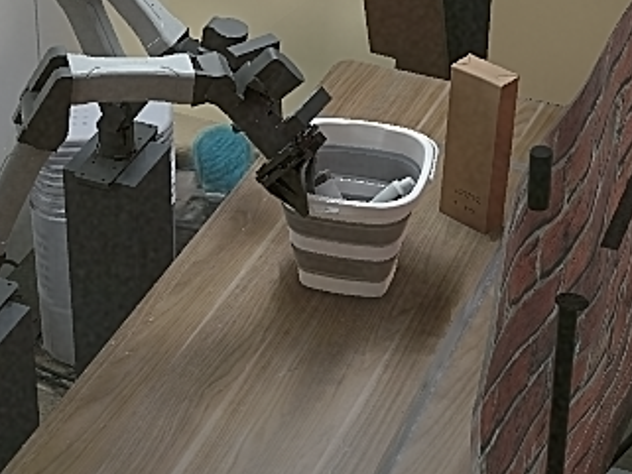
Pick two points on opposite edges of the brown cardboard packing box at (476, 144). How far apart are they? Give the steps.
Real size ≈ 10.9 cm
Edge pixels: (445, 141), (511, 148)
Size in pixels = √((511 − 445)² + (148 − 141)²) = 66 px
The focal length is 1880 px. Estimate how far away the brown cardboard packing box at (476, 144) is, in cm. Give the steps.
Depth = focal length × real size ÷ size in pixels = 1880 × 10.9 ÷ 66 = 310.5 cm
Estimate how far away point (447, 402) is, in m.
2.69
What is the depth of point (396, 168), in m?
2.96
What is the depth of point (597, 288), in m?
2.11
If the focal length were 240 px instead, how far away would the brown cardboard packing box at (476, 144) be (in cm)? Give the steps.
Depth = focal length × real size ÷ size in pixels = 240 × 10.9 ÷ 66 = 39.6 cm
